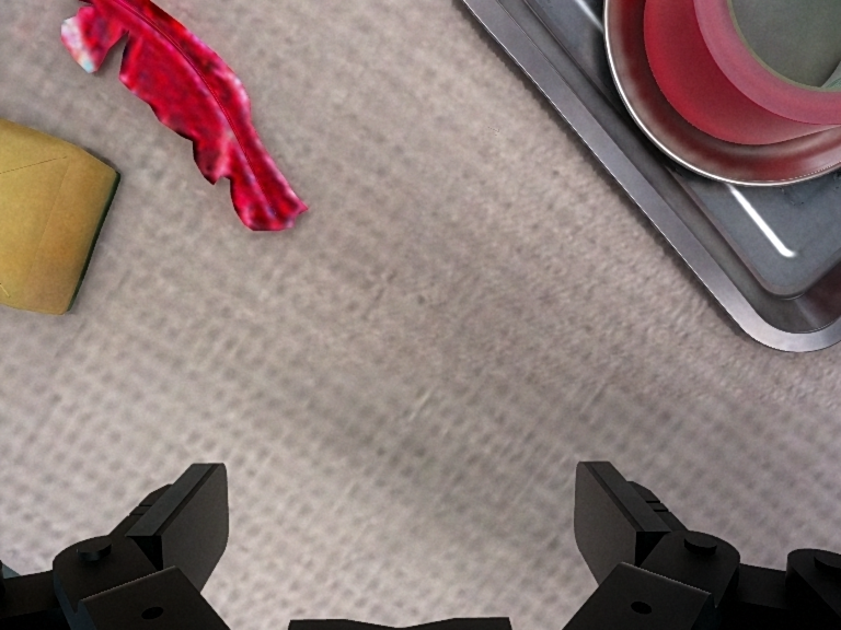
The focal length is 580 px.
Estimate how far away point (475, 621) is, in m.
0.082
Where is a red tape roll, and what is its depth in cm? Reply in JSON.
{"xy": [771, 111], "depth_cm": 20.6}
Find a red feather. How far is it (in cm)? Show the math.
Position in the image: (153, 54)
Opposite edges: (170, 129), (229, 68)
Span in pixels = √((229 − 170)² + (129 − 68)²) = 85 px
True span ≈ 3.6 cm
Distance = focal length × true span ÷ span in pixels = 580 × 3.6 ÷ 85 = 24.6 cm
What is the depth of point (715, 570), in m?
0.091
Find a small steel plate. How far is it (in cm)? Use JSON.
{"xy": [689, 144], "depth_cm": 24.9}
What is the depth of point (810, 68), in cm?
24.9
